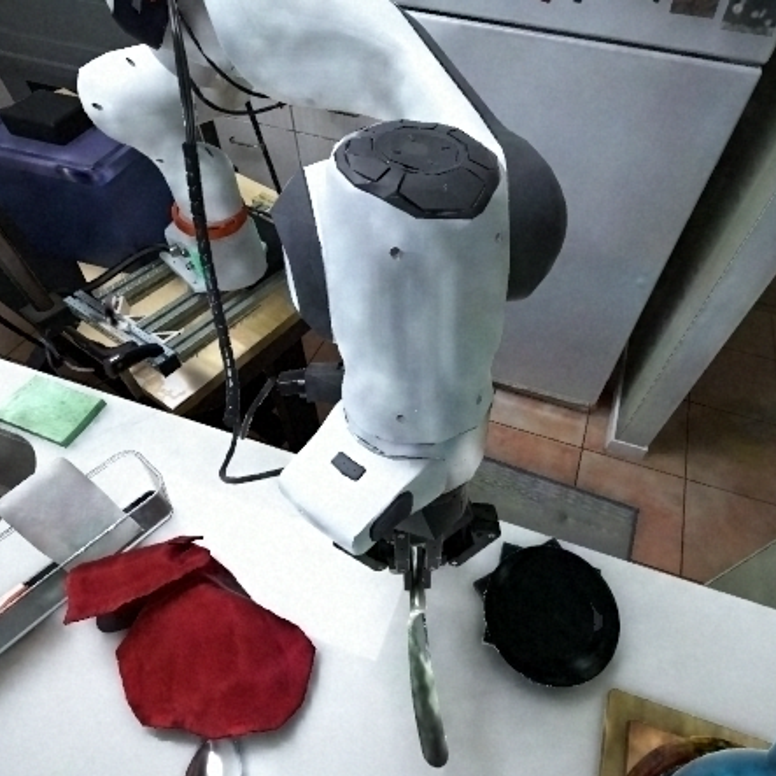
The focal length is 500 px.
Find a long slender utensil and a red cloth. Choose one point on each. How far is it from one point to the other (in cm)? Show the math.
Long slender utensil: pixel (426, 733), depth ≈ 38.3 cm
Red cloth: pixel (211, 652), depth ≈ 44.0 cm
Offset across the image ≈ 19.5 cm
Depth offset = 44.0 - 38.3 = 5.7 cm
Straight-line distance = √(offset across the image² + depth offset²) = √(19.5² + 5.7²) = 20.3 cm
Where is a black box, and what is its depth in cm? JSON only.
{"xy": [41, 107], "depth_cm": 90.2}
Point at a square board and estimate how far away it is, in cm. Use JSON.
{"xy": [633, 750], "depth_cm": 41.9}
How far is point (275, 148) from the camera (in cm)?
162.4
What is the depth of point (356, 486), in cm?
26.3
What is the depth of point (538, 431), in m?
1.753
